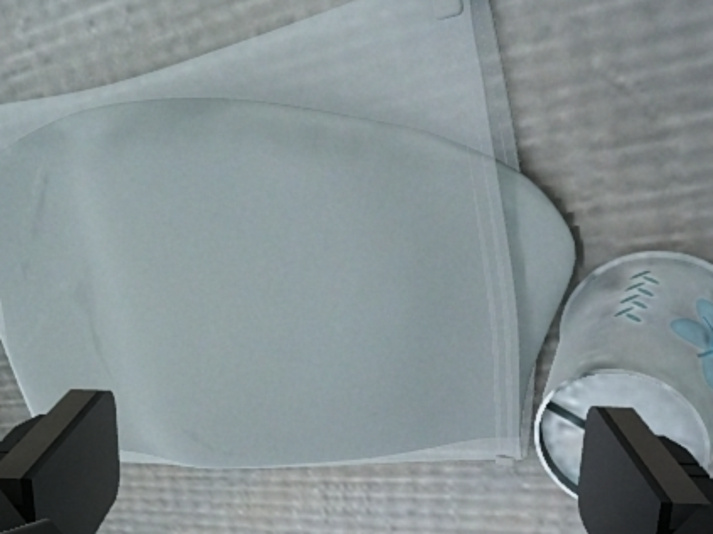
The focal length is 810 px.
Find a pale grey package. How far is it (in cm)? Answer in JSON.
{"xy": [225, 273], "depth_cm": 31.5}
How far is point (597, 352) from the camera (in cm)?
24.2
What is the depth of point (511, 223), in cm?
28.7
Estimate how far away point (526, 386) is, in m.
0.316
